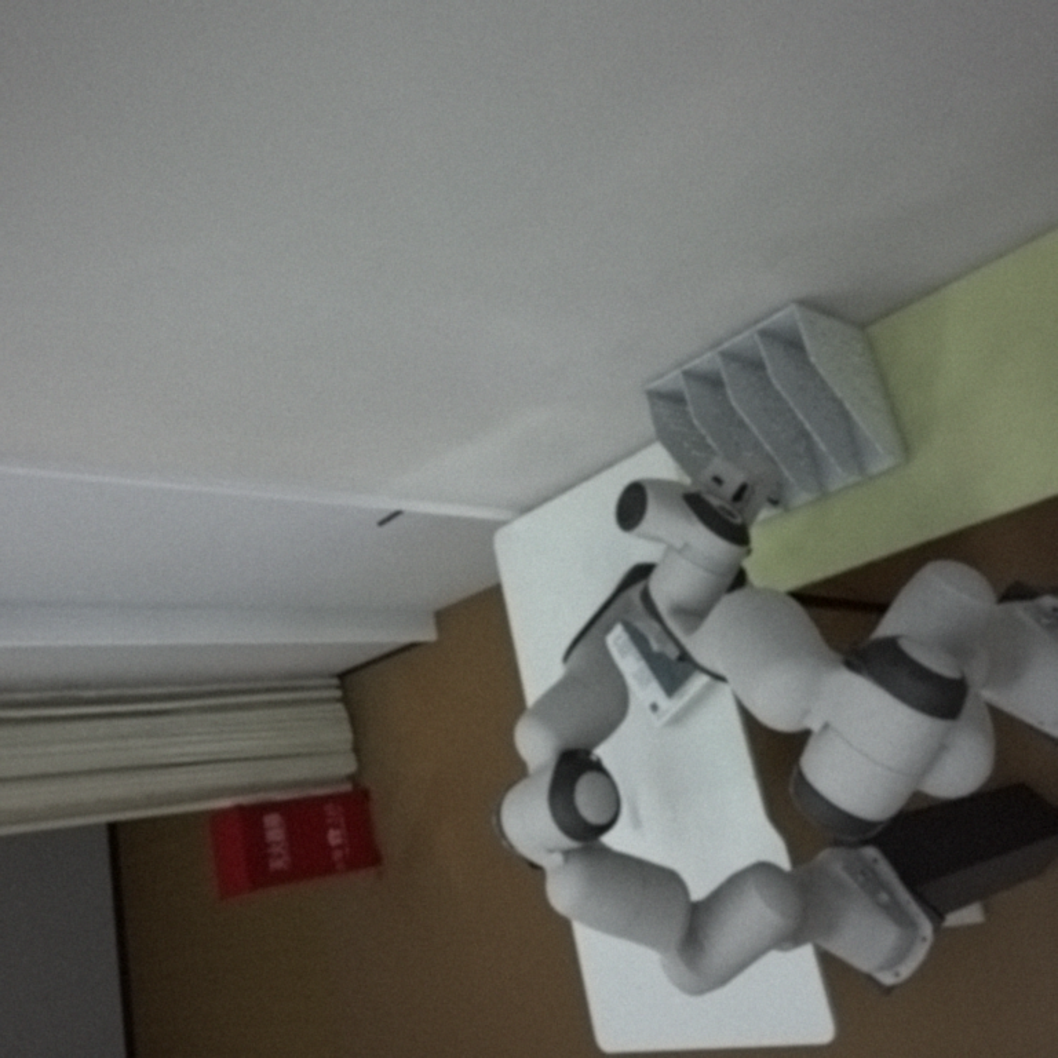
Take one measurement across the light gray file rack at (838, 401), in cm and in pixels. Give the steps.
True size ≈ 38.4 cm
Edges: (671, 457), (877, 372)
Apparent size = √((877 - 671)² + (457 - 372)²) = 223 px
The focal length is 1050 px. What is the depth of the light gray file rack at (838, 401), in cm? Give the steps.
Depth = focal length × true size / apparent size = 1050 × 38.4 / 223 = 180.8 cm
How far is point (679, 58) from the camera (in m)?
1.125
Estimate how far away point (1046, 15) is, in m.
1.174
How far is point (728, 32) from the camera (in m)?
1.101
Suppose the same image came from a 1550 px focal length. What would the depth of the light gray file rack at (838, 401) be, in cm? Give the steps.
Depth = focal length × true size / apparent size = 1550 × 38.4 / 223 = 266.9 cm
